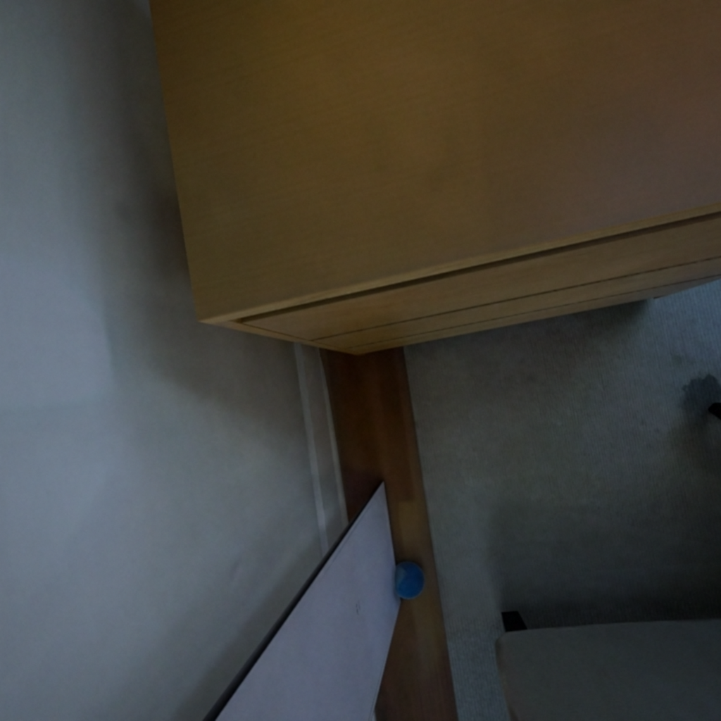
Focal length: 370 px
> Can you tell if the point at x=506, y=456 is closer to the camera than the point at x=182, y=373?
No.
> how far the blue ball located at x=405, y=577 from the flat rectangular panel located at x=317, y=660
~51.4 centimetres.
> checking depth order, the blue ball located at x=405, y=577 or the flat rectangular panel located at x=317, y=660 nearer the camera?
The flat rectangular panel.
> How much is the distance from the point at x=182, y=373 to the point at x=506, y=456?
~87.5 centimetres.
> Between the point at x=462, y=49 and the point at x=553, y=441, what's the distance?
~96.2 centimetres.
